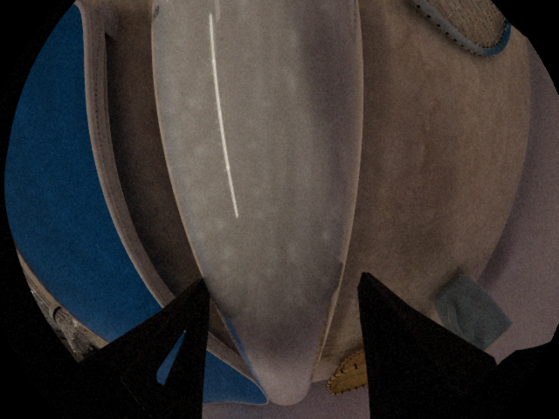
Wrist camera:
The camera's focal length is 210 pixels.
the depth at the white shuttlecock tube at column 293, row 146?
38 mm, roughly.
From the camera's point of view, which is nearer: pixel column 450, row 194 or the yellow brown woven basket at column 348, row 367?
Pixel column 450, row 194.
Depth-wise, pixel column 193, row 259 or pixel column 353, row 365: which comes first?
It looks like pixel column 193, row 259 is nearer.
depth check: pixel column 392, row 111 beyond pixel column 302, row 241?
yes
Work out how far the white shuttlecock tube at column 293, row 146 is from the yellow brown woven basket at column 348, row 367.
Somewhere around 263 mm.
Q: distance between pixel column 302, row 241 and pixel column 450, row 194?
Around 158 mm.
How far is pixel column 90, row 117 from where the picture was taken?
About 54 mm from the camera.
